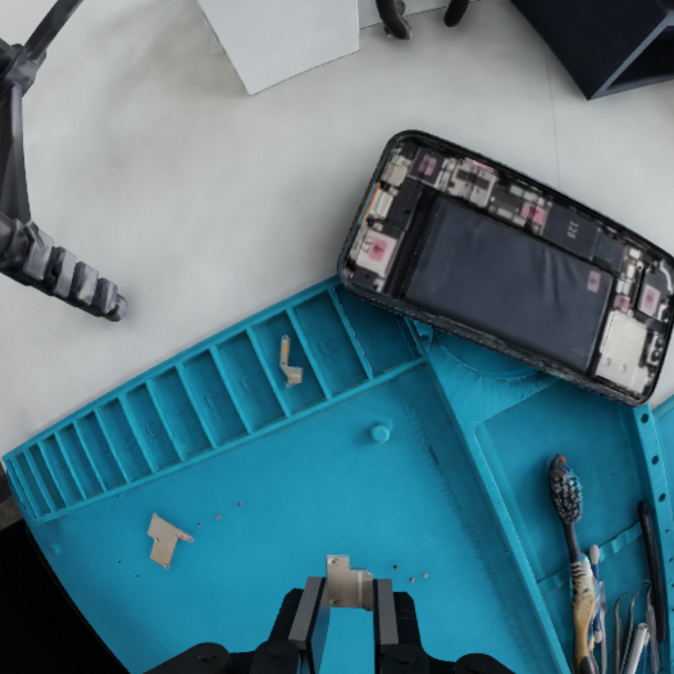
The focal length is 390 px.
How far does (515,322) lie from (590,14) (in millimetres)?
153

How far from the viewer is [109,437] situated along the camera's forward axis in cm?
17.3

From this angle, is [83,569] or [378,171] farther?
[83,569]

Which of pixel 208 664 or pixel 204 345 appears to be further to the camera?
pixel 204 345

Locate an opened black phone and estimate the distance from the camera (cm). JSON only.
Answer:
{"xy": [575, 260], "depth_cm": 13.4}

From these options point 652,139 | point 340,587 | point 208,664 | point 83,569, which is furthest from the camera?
point 83,569

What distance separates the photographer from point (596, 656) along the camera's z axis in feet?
0.496

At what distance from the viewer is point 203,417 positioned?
16.7 centimetres

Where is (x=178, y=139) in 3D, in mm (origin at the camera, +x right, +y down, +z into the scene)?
(-83, -99, 172)

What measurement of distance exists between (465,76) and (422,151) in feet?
0.208

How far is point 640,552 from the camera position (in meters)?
0.148

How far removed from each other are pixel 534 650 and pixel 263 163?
30.1 cm

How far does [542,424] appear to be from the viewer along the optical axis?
6.08 inches

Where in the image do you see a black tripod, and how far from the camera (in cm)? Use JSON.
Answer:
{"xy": [27, 251], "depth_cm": 10.8}

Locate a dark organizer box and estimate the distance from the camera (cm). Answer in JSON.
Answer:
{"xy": [601, 50], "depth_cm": 11.8}

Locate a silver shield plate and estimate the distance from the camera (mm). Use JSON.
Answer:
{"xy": [347, 578], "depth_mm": 123}

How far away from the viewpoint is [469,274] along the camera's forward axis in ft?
0.456

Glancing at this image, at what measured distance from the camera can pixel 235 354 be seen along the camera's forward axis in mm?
168

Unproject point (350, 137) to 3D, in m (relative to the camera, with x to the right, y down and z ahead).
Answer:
(0.005, -0.090, 0.163)

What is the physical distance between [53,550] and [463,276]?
282 millimetres

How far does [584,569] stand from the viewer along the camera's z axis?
14.1 cm
